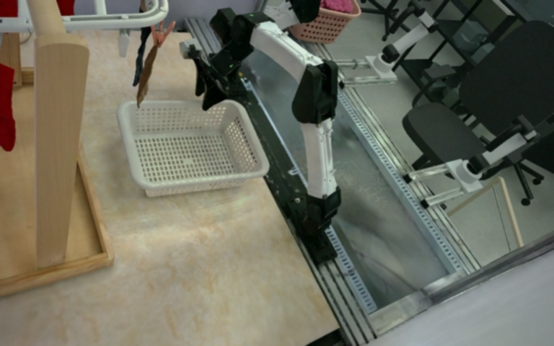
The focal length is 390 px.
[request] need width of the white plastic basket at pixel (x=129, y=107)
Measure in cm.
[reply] It's about 35.0 cm across.
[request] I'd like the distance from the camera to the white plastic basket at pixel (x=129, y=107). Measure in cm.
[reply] Roughly 99.4 cm from the viewpoint.
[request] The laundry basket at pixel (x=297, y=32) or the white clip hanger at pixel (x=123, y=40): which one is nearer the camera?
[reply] It looks like the white clip hanger is nearer.
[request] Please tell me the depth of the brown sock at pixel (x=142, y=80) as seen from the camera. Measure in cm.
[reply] It's roughly 64.8 cm from the lens.
